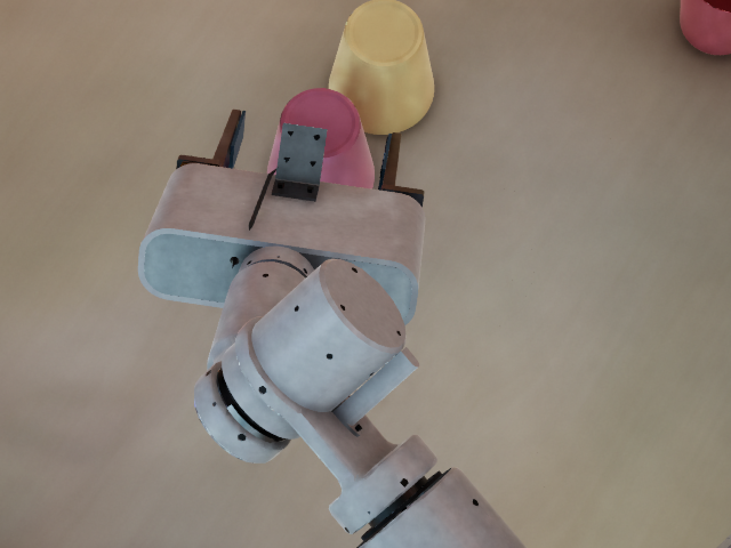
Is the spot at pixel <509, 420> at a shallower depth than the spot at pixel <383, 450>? no
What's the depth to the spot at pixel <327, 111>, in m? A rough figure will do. 1.4 m
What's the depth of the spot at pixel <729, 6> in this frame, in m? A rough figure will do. 1.5 m
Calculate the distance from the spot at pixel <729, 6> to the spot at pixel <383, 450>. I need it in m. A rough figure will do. 0.6 m
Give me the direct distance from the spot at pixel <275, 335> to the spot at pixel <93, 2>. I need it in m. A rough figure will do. 0.5 m
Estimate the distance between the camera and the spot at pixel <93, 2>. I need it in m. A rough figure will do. 1.5 m
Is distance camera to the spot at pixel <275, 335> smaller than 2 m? yes
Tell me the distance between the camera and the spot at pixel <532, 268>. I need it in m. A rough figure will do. 1.4 m
